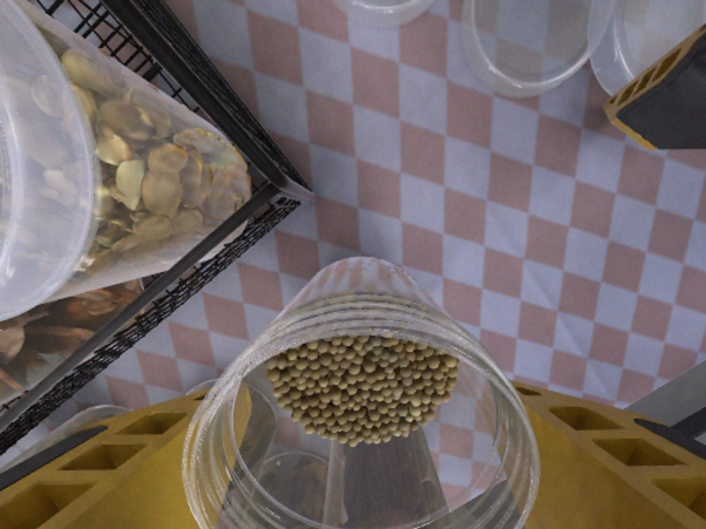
Prompt: For pointing straight at the black wire rack near (134, 13), is the needed shift up or down in the camera frame?
Response: up

Prompt: How far is the black wire rack near (134, 13) displaced sideways from the gripper fingers? [centimeters] No need to be exact. Say it as you would aloud.
Response: six centimetres left

